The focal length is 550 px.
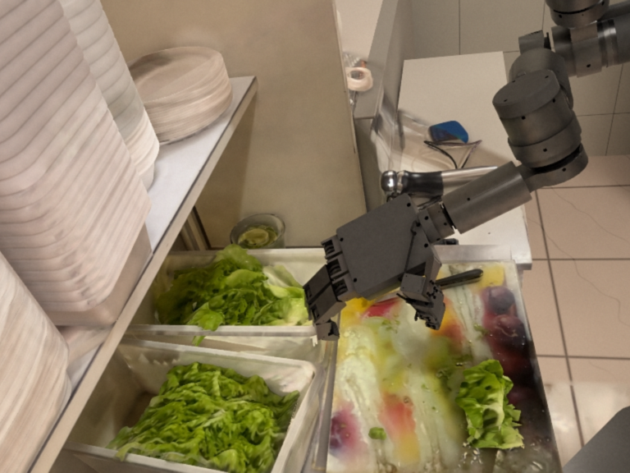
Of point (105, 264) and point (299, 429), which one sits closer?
point (105, 264)

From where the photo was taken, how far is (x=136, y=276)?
1.799 ft

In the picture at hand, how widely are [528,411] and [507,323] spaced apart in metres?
0.159

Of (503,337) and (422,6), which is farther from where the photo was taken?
(422,6)

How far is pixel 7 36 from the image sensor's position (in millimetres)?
371

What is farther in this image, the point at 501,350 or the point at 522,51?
the point at 501,350

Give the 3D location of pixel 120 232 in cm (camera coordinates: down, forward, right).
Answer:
(-0.3, 49.6, -17.3)

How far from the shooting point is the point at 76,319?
0.506m

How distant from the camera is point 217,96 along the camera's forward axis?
776 millimetres

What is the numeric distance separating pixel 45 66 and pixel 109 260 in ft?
0.523

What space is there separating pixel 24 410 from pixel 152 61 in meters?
0.615

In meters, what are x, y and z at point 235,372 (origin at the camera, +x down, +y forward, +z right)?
(0.197, 0.804, -0.116)

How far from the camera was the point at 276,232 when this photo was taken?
109.5 centimetres

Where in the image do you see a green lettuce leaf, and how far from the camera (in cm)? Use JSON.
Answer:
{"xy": [490, 386], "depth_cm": 70.4}

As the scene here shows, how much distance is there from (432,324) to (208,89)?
43.1cm

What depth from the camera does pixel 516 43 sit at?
2329 millimetres

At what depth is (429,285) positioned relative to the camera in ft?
2.002

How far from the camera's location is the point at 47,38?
413 mm
